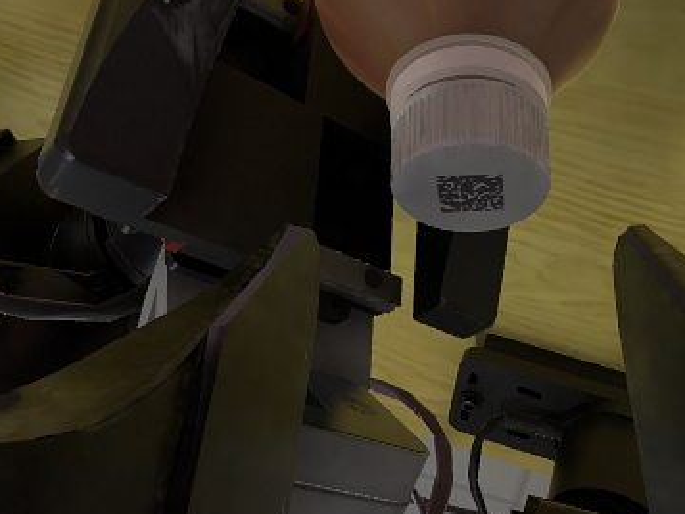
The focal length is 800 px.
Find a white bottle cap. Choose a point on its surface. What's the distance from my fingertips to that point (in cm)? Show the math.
Where the fingertips would meet: at (461, 221), depth ≈ 14.4 cm
White bottle cap: at (474, 148), depth ≈ 13.2 cm
Forward = object depth - fingertip depth = 13.2 - 14.4 = -1.2 cm
Right of the fingertips ≈ 0.2 cm
Down from the fingertips ≈ -1.2 cm
Total distance = sqrt(forward^2 + right^2 + down^2) = sqrt((-1.2)^2 + 0.2^2 + (-1.2)^2) = 1.7 cm
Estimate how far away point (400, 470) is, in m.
0.168
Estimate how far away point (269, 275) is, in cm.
11.5
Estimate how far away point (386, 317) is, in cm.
51.1
